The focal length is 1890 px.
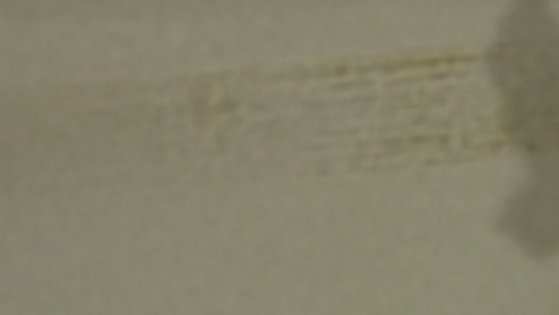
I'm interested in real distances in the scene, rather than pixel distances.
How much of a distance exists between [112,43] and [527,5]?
0.578 feet

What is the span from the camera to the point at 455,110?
30.37 inches

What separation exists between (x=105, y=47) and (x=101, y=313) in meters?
0.116

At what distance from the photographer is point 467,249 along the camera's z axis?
2.464 ft

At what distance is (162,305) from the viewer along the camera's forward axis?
76.2 centimetres

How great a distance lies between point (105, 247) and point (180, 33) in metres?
0.097

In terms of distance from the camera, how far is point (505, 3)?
30.84 inches

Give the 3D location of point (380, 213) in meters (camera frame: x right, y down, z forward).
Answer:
(0.041, 0.022, 0.761)

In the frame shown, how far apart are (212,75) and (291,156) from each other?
1.97 inches

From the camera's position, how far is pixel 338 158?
2.532 feet

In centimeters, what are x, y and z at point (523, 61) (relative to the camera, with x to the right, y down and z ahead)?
(10.1, -3.9, 77.4)

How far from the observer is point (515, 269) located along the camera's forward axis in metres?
0.745

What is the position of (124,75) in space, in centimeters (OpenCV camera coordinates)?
(-6.5, -3.4, 79.7)

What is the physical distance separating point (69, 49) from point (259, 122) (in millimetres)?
89

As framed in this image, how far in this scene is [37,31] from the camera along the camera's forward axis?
0.810 meters

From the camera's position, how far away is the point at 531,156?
760 mm

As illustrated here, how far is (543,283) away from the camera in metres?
0.742
